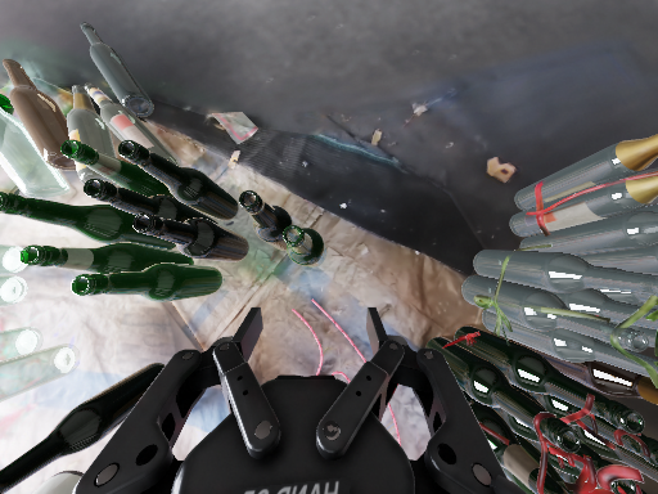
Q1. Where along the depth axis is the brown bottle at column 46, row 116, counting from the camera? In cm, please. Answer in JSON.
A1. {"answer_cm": 46.1}

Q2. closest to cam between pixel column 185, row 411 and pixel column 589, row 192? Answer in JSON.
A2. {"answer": "pixel column 185, row 411"}

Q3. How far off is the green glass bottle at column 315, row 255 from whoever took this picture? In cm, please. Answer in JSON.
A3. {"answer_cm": 34.0}

